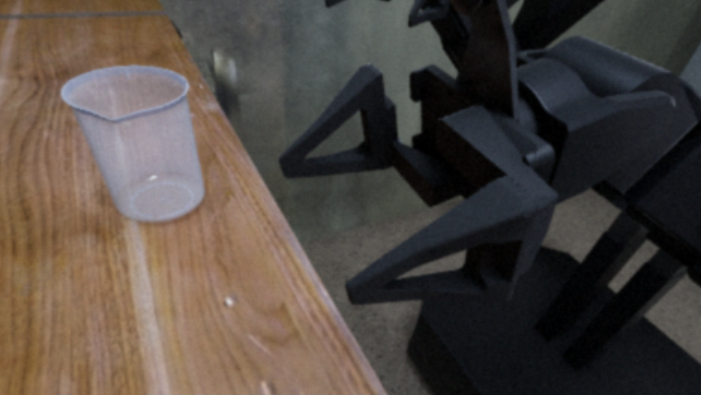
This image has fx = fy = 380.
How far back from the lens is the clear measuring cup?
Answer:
24.8 cm
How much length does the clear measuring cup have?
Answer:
11.4 cm
